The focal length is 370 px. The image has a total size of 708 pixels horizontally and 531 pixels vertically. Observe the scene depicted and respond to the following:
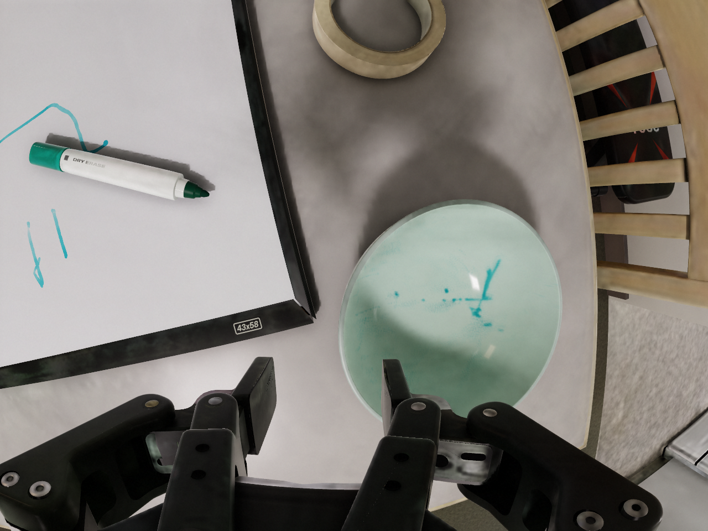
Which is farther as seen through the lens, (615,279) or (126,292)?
(615,279)

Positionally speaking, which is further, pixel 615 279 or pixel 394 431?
pixel 615 279

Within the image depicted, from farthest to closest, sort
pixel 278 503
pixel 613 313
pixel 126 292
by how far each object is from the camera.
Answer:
pixel 613 313 > pixel 126 292 > pixel 278 503

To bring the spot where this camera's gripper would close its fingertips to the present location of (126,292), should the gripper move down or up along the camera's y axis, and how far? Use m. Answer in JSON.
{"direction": "up", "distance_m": 0.026}

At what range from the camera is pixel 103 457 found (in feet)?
0.22

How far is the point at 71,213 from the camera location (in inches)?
8.56

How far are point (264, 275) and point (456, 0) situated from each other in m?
0.28

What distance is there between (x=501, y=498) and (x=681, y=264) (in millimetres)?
1253

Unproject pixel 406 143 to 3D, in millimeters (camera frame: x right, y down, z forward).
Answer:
(40, -92, 266)

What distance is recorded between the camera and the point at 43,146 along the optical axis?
0.19 m

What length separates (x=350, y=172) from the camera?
26.2cm

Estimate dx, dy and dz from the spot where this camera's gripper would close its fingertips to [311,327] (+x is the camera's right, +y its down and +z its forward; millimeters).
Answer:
(-21, 1, 130)

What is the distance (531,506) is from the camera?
6.7cm

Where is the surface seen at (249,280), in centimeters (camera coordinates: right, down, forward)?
(-7.2, 1.0, 24.5)

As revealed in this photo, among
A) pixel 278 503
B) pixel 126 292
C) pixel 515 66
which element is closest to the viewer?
pixel 278 503

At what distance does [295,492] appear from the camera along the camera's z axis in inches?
2.44

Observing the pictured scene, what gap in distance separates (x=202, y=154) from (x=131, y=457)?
0.662 ft

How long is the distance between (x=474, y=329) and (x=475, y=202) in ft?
0.39

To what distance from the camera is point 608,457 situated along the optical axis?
53.16 inches

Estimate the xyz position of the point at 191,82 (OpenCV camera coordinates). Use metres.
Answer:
(-0.116, -0.130, 0.222)

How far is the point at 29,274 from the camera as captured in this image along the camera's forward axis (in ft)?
0.70

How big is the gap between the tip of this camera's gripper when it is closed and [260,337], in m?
0.14

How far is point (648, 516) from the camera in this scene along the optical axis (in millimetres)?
39

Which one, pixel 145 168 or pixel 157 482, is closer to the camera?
pixel 157 482

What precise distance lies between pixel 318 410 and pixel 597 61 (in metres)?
0.94

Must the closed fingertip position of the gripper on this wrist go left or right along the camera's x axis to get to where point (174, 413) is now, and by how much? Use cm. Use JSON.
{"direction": "left", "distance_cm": 4.0}

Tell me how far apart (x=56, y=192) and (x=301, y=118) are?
200 millimetres
